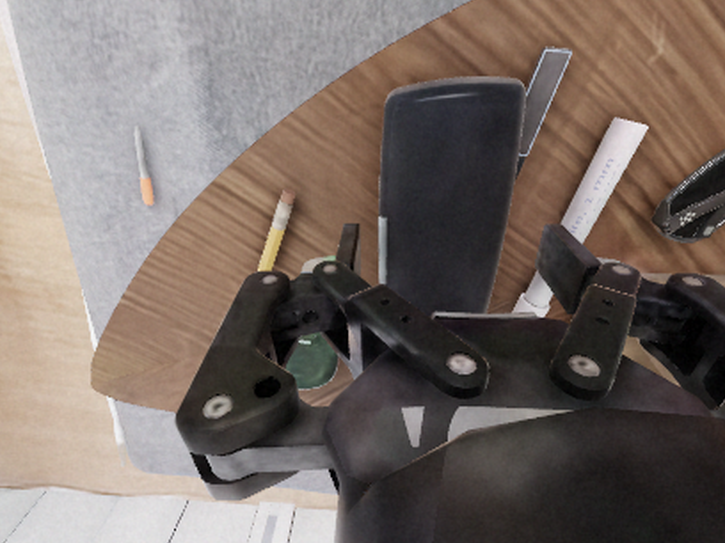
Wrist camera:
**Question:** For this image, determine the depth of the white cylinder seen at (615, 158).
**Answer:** From where the picture was taken, the white cylinder seen at (615, 158) is about 164 millimetres away.

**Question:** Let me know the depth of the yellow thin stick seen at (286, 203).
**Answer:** The distance between the lens and the yellow thin stick seen at (286, 203) is 192 millimetres.

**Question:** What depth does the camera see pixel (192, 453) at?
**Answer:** The camera sees pixel (192, 453) at a depth of 75 millimetres.

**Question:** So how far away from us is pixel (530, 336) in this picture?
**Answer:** In camera coordinates, pixel (530, 336) has a depth of 91 millimetres.

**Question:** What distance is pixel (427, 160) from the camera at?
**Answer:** The camera is separated from pixel (427, 160) by 149 millimetres.

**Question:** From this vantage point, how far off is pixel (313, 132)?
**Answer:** In this image, the depth of pixel (313, 132) is roughly 180 millimetres.

